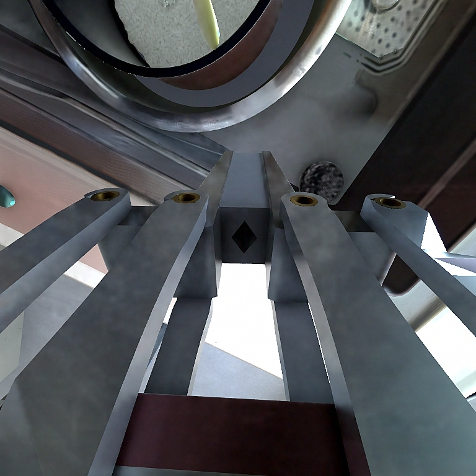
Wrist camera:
distance from fingertips to the pale yellow spoon?
=> 145 millimetres
What side-to-side motion aligns the claw with the spot at (110, 119)?
=> left 133 millimetres
Should the end effector go left or right so it's aligned with the spot at (112, 45)?
=> left
State the distance between the gripper fingertips and the spot at (25, 95).
=> 196 millimetres
